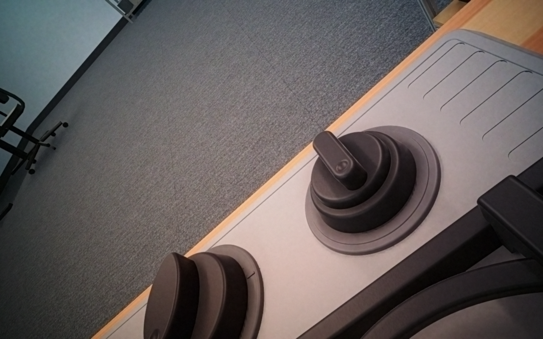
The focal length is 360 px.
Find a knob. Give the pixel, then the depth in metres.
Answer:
(347, 195), 0.107 metres

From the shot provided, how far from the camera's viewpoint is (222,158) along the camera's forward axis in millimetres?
1321

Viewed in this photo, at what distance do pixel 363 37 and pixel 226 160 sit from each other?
24.16 inches

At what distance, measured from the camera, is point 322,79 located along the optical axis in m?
1.167

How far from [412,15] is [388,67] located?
0.623 ft

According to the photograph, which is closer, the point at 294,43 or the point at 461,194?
the point at 461,194

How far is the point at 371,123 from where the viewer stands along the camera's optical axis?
137 mm

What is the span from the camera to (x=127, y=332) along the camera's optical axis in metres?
0.169

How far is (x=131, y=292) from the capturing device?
1.243 meters

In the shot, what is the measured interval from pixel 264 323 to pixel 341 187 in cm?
5.3

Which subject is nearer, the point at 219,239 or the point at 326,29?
the point at 219,239

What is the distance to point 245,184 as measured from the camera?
113.7cm

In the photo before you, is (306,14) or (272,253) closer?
(272,253)

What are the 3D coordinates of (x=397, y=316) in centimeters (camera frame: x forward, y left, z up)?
(8.0, -2.8, -3.2)

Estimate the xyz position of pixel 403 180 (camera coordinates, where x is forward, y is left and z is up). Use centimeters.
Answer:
(10.5, -3.8, -0.3)

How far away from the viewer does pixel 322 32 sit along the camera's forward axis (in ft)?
4.362

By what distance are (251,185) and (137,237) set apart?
1.996 feet

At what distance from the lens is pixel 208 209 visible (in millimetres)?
1201
